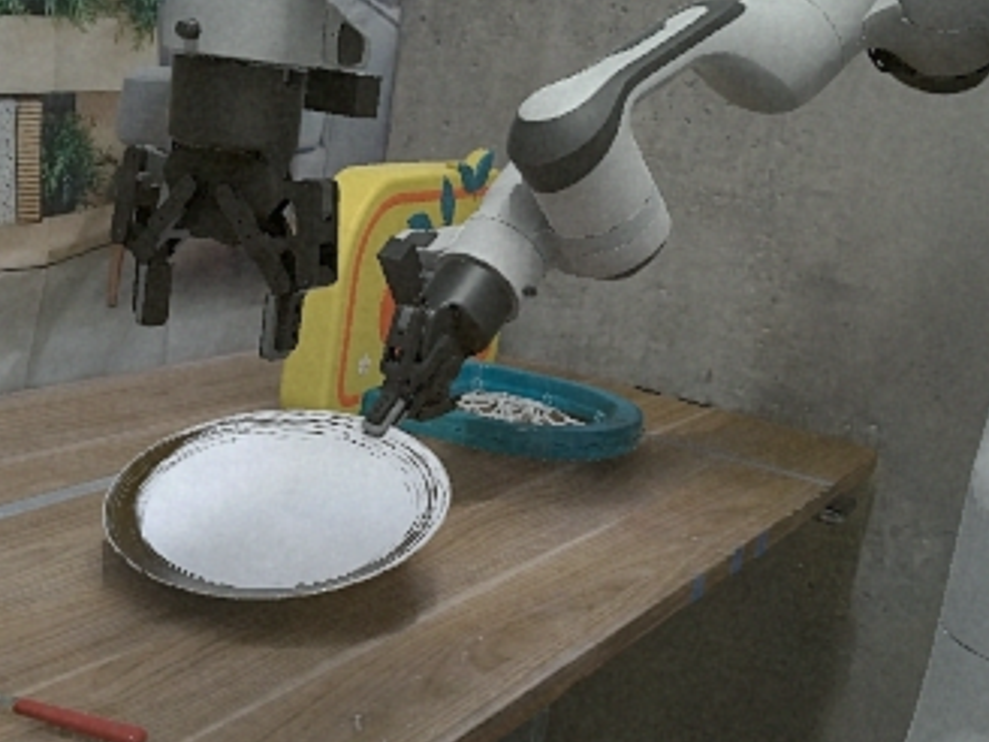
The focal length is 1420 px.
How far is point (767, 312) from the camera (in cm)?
181.5
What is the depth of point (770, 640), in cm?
185.3
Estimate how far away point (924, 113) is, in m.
1.688
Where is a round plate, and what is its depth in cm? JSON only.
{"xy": [306, 499], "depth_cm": 109.7}
